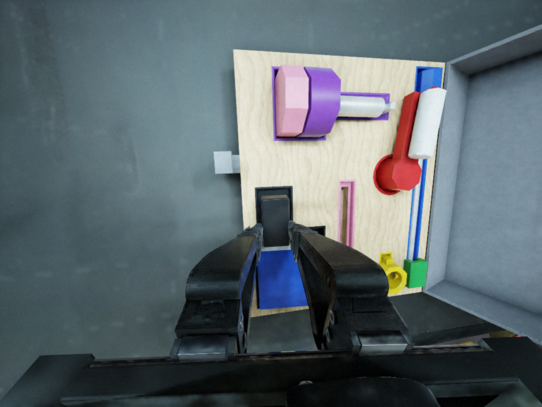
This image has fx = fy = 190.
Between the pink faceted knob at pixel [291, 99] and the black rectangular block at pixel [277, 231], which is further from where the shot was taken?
the black rectangular block
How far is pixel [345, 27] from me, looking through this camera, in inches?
6.5 in
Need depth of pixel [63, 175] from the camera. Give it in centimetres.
14.9 cm
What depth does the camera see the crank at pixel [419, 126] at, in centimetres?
14.1 cm
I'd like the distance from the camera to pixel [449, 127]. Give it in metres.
0.173 m
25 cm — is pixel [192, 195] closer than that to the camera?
yes
